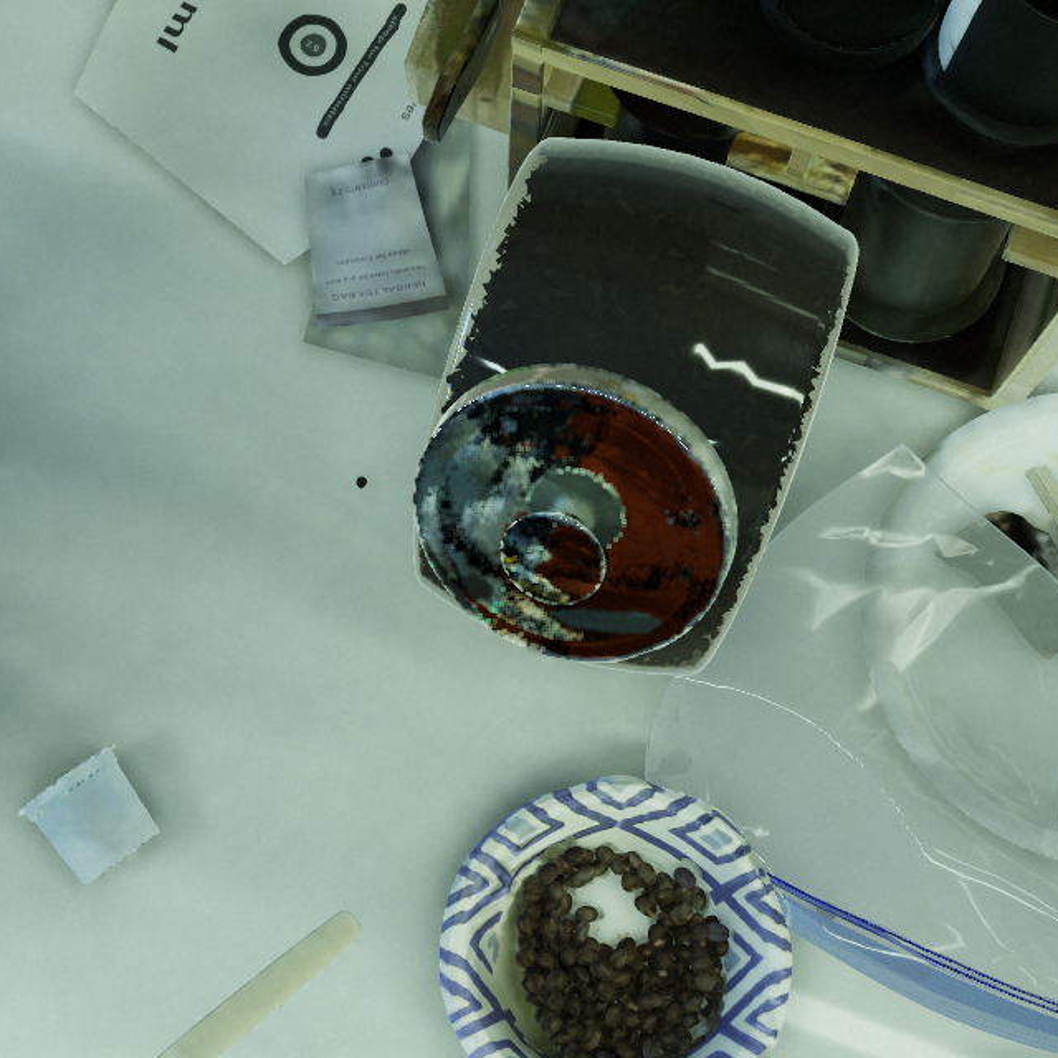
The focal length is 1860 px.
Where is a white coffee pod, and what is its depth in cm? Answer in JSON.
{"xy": [108, 810], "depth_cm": 81.4}
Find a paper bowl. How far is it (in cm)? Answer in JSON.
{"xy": [476, 1000], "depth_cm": 80.4}
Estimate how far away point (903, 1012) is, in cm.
83.7
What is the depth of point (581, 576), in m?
0.711
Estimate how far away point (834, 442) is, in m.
0.909
